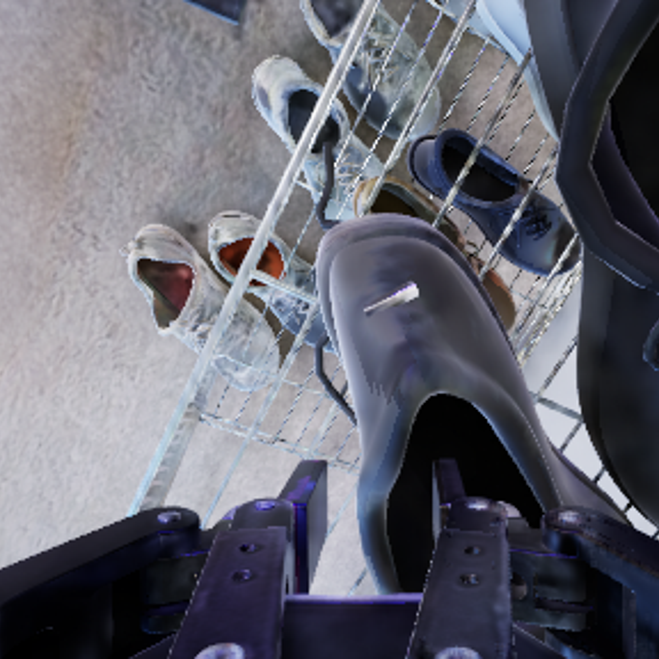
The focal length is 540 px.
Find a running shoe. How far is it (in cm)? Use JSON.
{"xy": [165, 273], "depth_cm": 75.4}
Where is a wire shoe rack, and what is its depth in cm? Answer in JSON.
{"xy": [197, 403], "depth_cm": 71.0}
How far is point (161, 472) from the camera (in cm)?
56.9
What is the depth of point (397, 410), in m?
0.13
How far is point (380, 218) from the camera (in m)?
0.21
